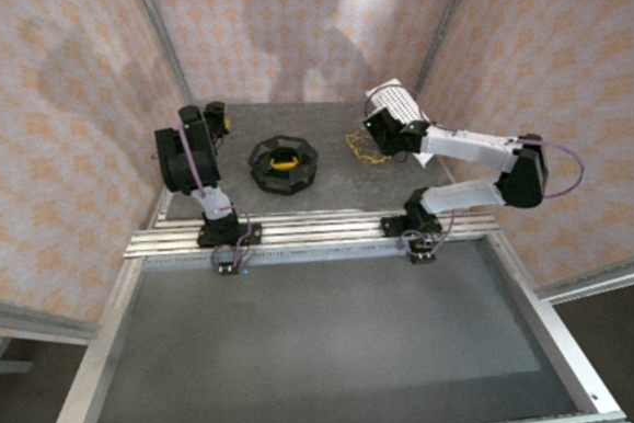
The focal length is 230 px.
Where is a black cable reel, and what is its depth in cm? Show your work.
Pixel: (284, 153)
Endpoints: (248, 159), (316, 170)
Size in the image = √((316 − 248)² + (170 − 159)²) = 69 px
Real size ≈ 26.1 cm
Distance = focal length × real size / size in the image = 230 × 26.1 / 69 = 87.0 cm
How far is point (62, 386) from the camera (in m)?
1.079
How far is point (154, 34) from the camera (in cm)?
95.9
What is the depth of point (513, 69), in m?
0.733
